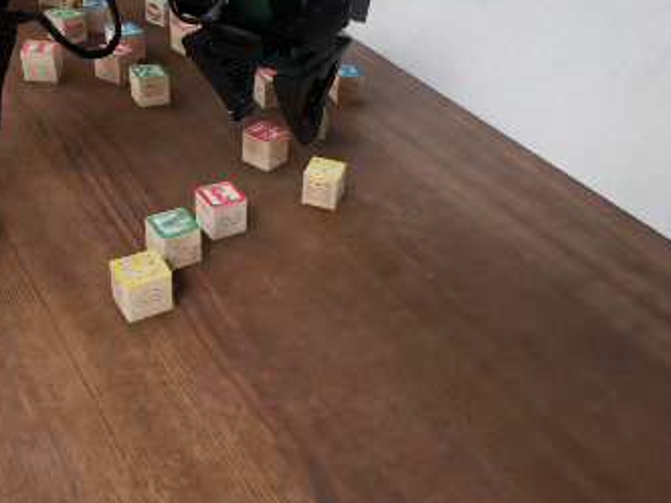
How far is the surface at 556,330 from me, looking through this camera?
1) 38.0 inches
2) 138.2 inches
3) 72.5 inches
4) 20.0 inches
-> 4
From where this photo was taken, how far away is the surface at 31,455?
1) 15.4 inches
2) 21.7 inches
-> 1
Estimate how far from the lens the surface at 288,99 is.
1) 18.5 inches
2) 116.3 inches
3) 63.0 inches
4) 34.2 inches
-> 1
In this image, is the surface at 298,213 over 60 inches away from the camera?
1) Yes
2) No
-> 2
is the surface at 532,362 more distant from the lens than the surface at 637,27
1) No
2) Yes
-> 1
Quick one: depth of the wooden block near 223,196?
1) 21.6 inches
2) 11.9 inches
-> 1
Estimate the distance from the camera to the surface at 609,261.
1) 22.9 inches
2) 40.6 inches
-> 1
